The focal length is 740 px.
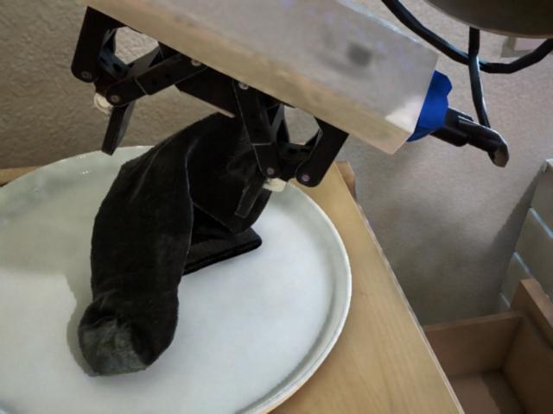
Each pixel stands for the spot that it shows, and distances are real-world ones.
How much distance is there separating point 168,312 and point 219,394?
0.189 ft

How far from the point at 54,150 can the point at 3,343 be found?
0.943 feet

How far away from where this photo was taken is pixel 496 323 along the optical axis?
0.787 m

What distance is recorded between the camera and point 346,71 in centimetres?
25.7

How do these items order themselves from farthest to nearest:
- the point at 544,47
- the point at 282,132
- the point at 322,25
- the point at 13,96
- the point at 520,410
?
the point at 520,410 → the point at 13,96 → the point at 282,132 → the point at 544,47 → the point at 322,25

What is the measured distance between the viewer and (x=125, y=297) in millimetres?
409

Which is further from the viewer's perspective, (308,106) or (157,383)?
(157,383)

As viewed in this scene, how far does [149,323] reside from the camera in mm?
398

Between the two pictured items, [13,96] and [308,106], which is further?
[13,96]

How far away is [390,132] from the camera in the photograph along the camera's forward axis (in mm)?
260

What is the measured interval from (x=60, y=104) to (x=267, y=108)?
341mm

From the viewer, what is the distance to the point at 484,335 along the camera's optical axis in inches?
31.31

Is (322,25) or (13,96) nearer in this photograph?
(322,25)

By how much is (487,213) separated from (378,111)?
666 mm

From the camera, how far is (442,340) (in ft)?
2.569

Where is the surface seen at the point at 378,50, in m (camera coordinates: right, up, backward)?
(0.036, 0.056, -0.264)

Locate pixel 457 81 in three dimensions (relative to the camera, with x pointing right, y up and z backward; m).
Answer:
(0.183, 0.127, -0.748)

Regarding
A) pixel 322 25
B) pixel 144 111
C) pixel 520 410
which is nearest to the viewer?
pixel 322 25

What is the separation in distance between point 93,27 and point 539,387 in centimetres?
61.5

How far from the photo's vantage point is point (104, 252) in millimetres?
433

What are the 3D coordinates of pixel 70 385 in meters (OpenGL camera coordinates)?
(-0.116, -0.100, -0.415)

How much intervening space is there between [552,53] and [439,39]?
0.475 meters

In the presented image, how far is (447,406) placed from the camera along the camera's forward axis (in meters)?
0.428
